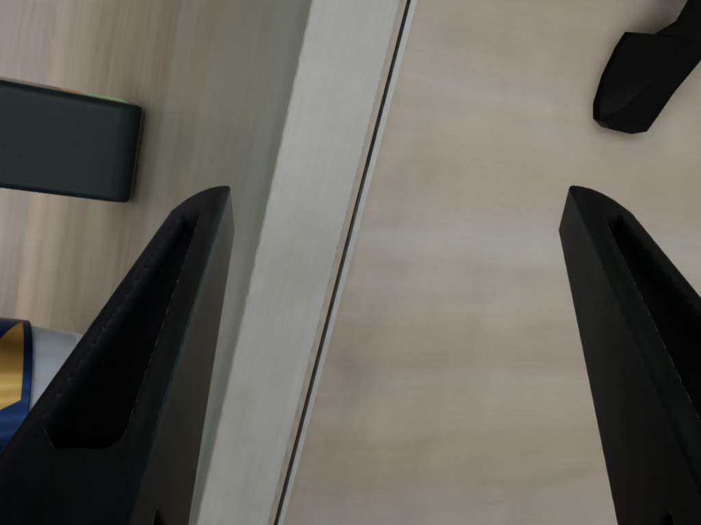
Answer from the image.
How far into the scene is the spot at pixel (409, 122), counting from the camera?
Answer:
~16.3 cm.
How distant is the spot at pixel (72, 524) from the spot at pixel (326, 310)?
Answer:
~10.6 cm.
If I'm looking through this camera, how far away is the spot at pixel (351, 117)?
Answer:
~15.2 cm.
From the camera, how far is the spot at pixel (69, 370)?
Answer:
~8.3 cm.
What depth does the camera see the spot at pixel (326, 310) at?
Answer:
~17.0 cm.
How far into the scene is the spot at pixel (385, 379), counting from the camera?
Answer:
~18.6 cm.
Is it the case that the spot at pixel (72, 524) is closer to the camera than the spot at pixel (576, 222)? Reply YES or NO.
Answer:
YES.
